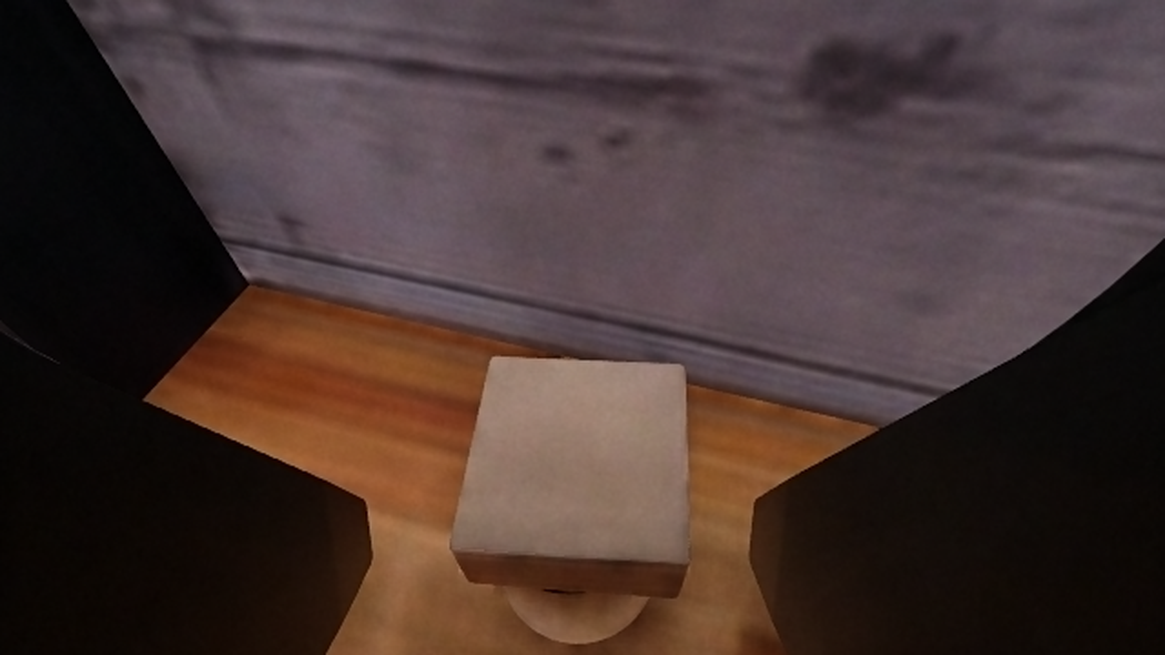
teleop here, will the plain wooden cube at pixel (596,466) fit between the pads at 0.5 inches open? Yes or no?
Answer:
no
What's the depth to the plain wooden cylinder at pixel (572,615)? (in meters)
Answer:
It's 0.092 meters away.
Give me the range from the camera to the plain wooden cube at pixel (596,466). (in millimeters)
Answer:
80 millimeters.
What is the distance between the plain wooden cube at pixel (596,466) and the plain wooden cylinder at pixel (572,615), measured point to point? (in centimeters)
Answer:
It's about 2.8 centimeters.
